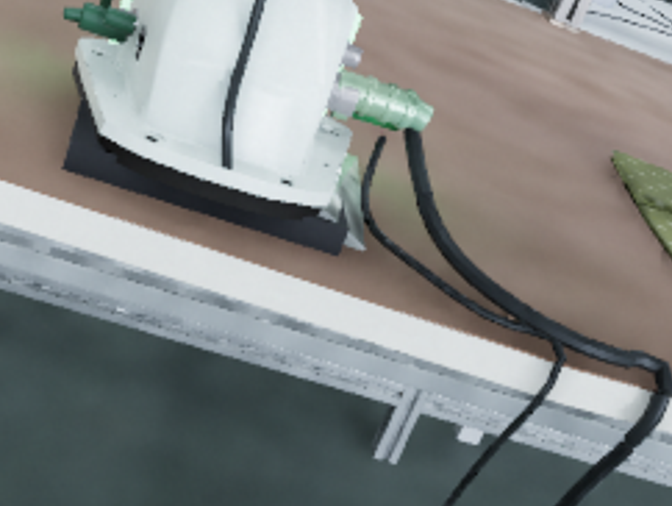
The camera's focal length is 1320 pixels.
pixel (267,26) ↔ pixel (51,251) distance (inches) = 7.1
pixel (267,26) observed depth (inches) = 30.1
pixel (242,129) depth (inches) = 29.8
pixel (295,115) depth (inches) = 30.0
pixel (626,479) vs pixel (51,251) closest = pixel (51,251)
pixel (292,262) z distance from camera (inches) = 29.6
